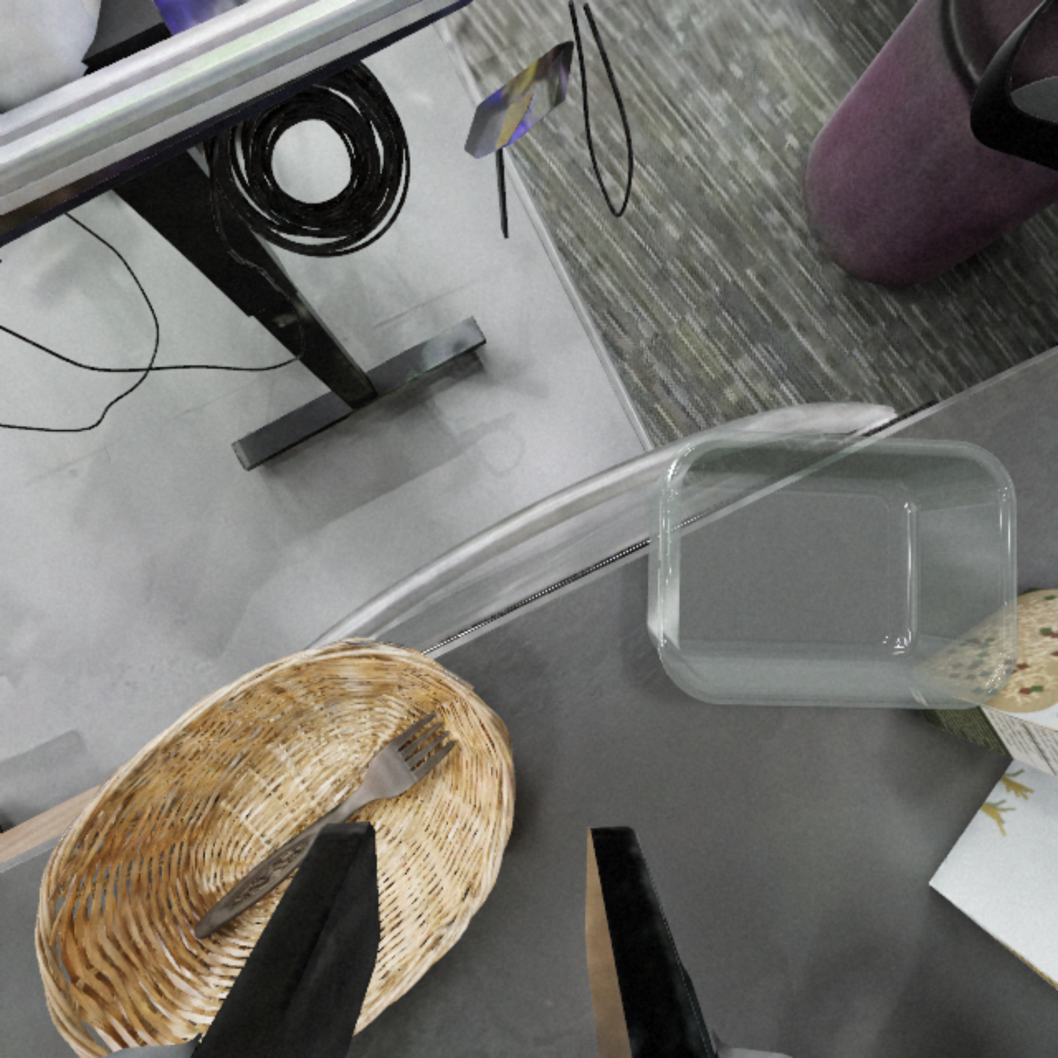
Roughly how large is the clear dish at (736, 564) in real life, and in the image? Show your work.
True span ≈ 17.6 cm
Edges: (648, 565), (1016, 573)
Apparent span = √((1016 − 648)² + (573 − 565)²) = 368 px
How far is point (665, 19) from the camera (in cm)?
123.0
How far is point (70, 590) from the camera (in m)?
1.105
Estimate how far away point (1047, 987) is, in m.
0.299
